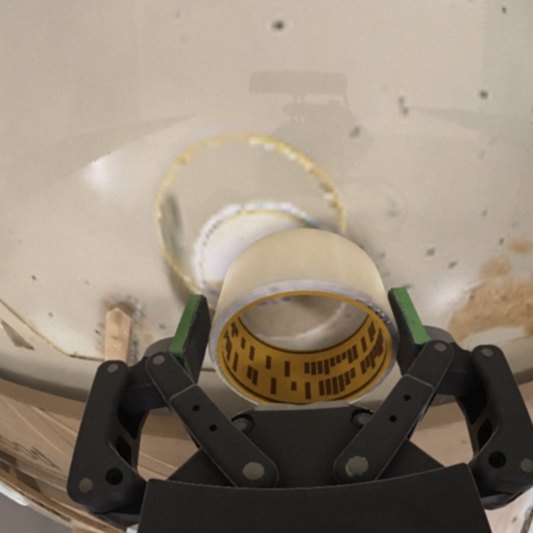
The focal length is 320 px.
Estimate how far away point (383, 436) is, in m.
0.07
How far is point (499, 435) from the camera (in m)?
0.07
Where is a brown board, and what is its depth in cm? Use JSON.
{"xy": [42, 476], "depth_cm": 26.8}
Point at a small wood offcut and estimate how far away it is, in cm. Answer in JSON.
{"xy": [120, 335], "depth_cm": 17.2}
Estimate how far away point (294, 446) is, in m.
0.08
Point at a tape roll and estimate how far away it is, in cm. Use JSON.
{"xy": [323, 271], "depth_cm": 11.8}
